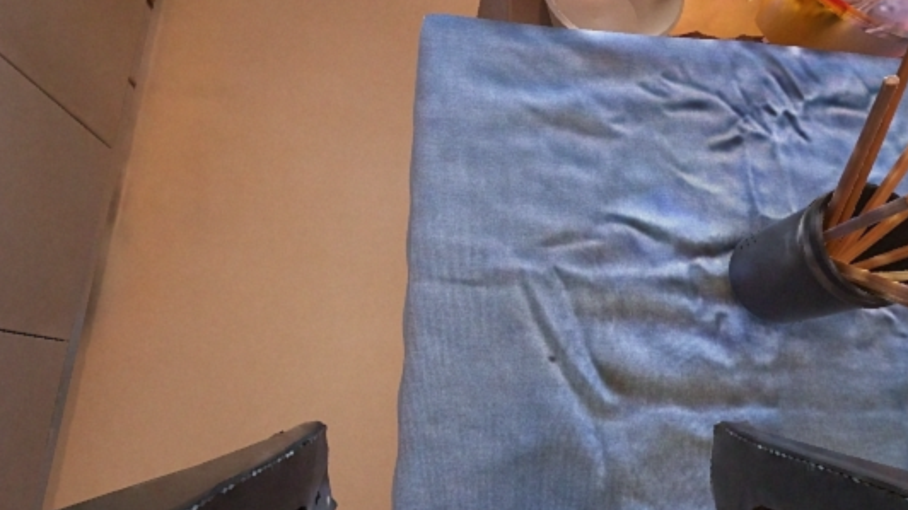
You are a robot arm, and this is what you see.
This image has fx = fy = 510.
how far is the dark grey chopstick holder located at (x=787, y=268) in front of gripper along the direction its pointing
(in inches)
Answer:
10.4 in more.
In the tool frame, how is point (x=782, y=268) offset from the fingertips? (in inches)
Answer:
In gripper coordinates, the offset from the fingertips to point (x=782, y=268) is 8.2 in to the right, 1.4 in down and 10.5 in forward.
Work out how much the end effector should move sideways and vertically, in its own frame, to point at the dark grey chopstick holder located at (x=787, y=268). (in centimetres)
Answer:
To center the dark grey chopstick holder located at (x=787, y=268) on the tool axis, the gripper moves 21.0 cm to the right and 3.4 cm down.
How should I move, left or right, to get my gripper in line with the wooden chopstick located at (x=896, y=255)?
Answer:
Right, I think.
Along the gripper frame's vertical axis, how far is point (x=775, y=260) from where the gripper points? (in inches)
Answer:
The TCP, moving up or down in the gripper's frame to center on point (x=775, y=260), needs to go 1.2 in down.
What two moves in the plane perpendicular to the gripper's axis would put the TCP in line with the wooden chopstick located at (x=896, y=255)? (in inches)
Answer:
Go 10.7 in to the right and 0.9 in down.
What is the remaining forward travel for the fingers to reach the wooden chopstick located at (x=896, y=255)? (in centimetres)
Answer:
I'd say 25.0 cm.
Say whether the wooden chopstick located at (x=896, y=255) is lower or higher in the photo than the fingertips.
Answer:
The wooden chopstick located at (x=896, y=255) is higher in the photo.
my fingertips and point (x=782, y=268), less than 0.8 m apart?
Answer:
yes
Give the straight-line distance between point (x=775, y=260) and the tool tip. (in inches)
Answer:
Looks like 13.6 in.
